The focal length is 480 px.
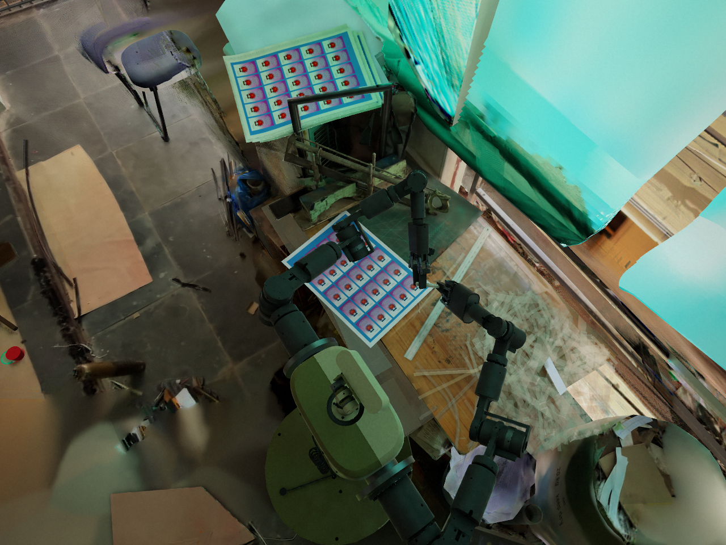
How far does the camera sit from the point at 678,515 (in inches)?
56.98

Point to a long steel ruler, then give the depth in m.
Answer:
(439, 304), 1.770 m

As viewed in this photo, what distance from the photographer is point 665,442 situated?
154.3 centimetres

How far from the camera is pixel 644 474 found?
4.917ft

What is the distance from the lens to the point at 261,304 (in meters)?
1.383

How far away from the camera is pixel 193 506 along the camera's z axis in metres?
2.145

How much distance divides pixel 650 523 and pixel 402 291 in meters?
1.038

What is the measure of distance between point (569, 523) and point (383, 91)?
1.588 m

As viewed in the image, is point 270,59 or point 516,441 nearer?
point 516,441

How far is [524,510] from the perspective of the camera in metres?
1.784

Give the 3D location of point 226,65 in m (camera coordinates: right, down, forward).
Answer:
(-0.499, -0.757, 1.771)

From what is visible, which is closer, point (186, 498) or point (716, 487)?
point (716, 487)

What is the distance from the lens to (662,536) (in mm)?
1421

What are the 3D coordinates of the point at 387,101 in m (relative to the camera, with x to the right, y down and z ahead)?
(0.084, -0.585, 1.656)

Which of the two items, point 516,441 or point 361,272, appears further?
point 361,272

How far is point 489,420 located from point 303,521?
0.967 meters

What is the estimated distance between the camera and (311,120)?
1.706 m

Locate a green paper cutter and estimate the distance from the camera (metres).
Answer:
(376,172), 1.799 metres

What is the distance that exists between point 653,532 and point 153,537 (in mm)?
1917

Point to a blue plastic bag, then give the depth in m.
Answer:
(248,183), 2.643 m
